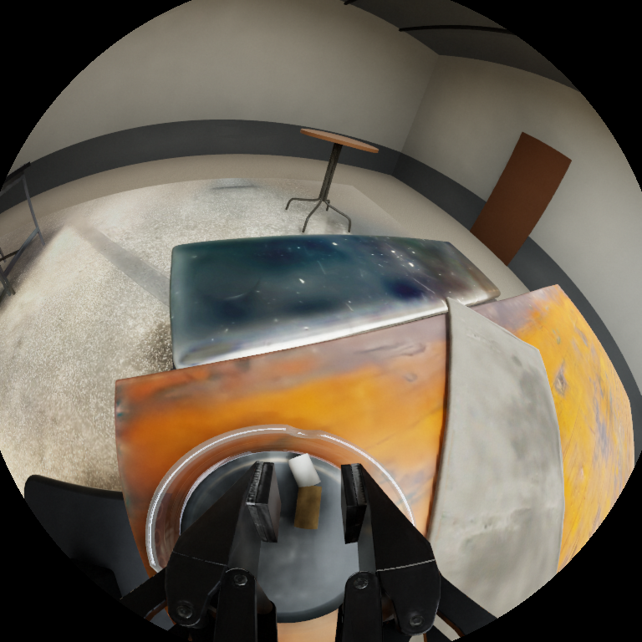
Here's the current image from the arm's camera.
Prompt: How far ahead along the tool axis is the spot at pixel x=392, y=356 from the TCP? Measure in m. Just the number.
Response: 0.10

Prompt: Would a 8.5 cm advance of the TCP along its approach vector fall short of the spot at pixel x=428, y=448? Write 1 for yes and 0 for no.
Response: 0

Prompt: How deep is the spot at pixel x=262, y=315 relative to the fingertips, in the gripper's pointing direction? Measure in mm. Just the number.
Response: 397

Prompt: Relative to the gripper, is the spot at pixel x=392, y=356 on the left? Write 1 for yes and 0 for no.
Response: 0

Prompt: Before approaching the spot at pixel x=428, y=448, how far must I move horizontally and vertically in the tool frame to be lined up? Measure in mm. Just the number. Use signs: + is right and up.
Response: (72, -25)

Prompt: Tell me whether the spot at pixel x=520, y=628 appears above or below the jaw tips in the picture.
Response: below

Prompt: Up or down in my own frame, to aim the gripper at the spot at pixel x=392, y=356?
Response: up

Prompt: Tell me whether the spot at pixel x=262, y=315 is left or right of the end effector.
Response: left

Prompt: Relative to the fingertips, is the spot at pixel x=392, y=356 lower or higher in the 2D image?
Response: higher

